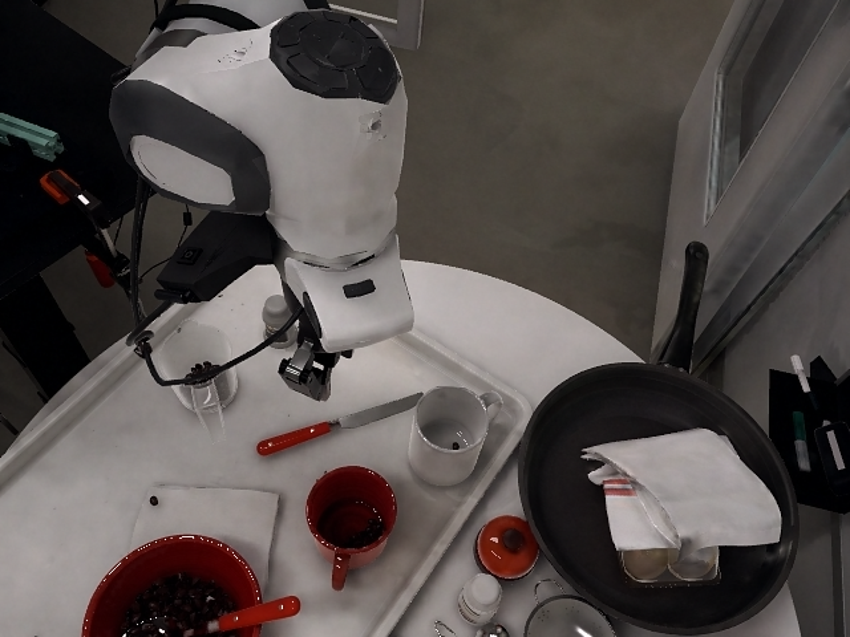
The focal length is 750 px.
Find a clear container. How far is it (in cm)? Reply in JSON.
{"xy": [191, 339], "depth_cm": 86.7}
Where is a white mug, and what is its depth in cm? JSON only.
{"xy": [436, 409], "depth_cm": 86.2}
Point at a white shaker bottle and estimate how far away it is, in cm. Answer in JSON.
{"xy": [486, 595], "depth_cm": 73.3}
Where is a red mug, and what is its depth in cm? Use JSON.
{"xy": [338, 507], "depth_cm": 83.4}
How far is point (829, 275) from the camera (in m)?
1.315
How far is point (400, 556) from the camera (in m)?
0.811
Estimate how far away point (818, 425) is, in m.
1.112
